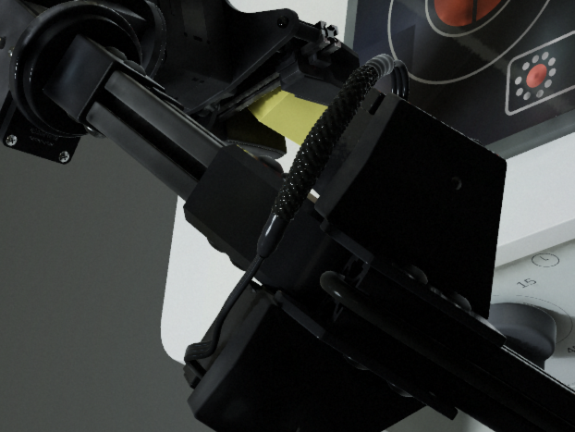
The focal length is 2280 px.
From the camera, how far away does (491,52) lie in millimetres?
981

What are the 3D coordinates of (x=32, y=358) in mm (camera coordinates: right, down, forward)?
(-247, 138, 2205)

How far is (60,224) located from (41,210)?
0.156ft

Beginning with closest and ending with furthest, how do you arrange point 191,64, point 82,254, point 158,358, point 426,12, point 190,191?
point 190,191 < point 191,64 < point 426,12 < point 158,358 < point 82,254

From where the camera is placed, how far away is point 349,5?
1073mm

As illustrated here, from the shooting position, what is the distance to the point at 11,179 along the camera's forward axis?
238.1cm

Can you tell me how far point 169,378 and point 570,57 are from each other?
3.698 ft

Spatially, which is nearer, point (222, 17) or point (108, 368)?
point (222, 17)

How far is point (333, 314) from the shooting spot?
1.976 feet

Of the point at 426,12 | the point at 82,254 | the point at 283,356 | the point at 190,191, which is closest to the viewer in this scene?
the point at 283,356

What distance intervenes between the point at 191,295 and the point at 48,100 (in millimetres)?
303

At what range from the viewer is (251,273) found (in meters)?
0.608

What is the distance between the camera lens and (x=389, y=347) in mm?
602

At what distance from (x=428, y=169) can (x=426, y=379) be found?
2.21 inches

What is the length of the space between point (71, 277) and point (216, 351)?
1585 millimetres

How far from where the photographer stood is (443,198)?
0.615 m

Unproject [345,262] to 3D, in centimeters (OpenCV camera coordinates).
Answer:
(1.6, 1.3, 64.2)

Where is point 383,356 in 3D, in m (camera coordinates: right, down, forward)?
(0.025, 0.037, 0.602)

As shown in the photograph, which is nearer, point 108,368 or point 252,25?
point 252,25

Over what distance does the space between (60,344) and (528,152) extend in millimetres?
1286

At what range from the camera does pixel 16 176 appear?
2.378 metres

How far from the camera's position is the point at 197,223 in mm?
683

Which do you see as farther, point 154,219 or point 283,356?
point 154,219
